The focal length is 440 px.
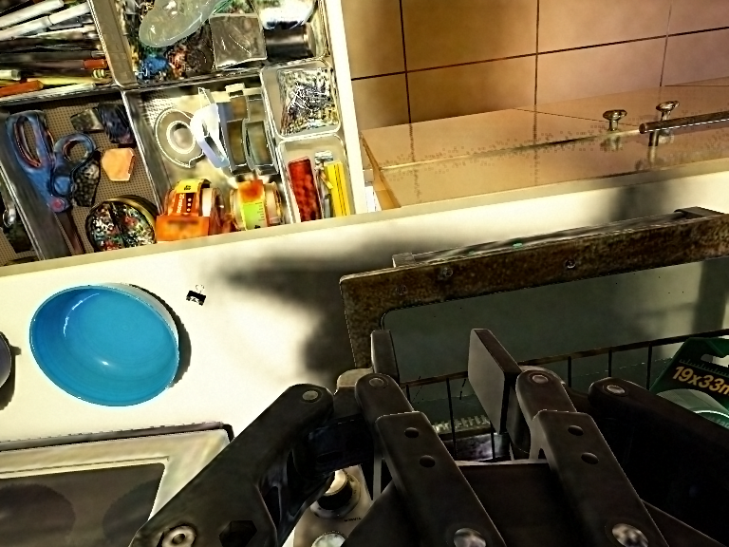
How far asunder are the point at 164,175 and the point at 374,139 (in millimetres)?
497

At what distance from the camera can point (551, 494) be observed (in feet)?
0.28

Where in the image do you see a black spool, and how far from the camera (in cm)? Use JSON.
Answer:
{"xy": [279, 49], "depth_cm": 46.1}

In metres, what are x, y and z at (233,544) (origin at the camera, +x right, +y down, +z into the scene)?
(-0.023, 0.047, 0.076)

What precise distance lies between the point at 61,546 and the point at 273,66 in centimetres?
45.2

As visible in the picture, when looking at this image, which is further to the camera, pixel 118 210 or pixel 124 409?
pixel 118 210

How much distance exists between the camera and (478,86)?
47.55 inches

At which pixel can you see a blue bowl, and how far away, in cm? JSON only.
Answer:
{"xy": [117, 323], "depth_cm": 39.5}

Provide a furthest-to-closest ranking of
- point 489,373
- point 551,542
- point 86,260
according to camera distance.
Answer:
point 86,260 > point 489,373 > point 551,542

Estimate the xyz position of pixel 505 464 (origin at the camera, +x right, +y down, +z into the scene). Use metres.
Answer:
(0.030, 0.041, 0.093)

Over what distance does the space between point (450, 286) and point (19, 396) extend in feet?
1.40

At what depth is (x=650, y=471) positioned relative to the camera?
11.6cm

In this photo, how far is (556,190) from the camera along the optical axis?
392 millimetres

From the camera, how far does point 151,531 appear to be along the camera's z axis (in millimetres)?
74

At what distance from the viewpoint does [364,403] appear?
11.3 cm

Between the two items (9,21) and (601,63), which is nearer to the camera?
(9,21)

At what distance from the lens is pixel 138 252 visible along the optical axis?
39.0 cm

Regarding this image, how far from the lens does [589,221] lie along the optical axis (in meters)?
0.39

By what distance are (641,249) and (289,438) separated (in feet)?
1.07
